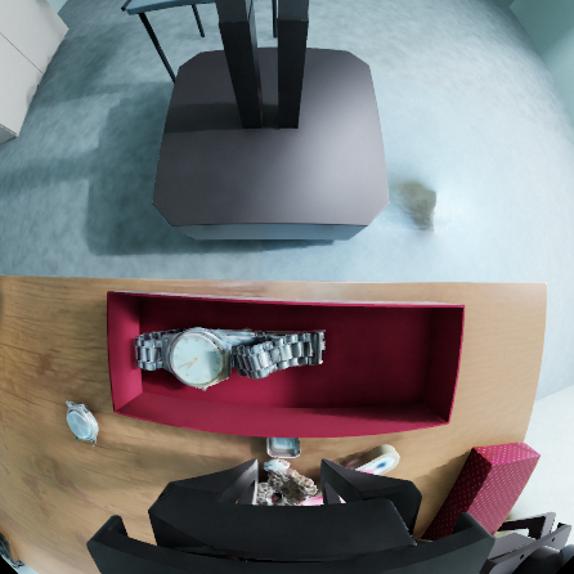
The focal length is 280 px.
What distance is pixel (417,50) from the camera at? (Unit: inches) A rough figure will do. It's roughly 35 inches from the lens.
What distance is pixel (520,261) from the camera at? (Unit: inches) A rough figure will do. It's roughly 35 inches from the lens.
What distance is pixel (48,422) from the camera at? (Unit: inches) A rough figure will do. It's roughly 6 inches from the lens.
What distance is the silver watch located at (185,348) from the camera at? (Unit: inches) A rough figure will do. It's roughly 5 inches from the lens.
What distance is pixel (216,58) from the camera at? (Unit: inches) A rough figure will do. It's roughly 25 inches from the lens.
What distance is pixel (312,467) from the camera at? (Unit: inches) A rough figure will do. It's roughly 6 inches from the lens.
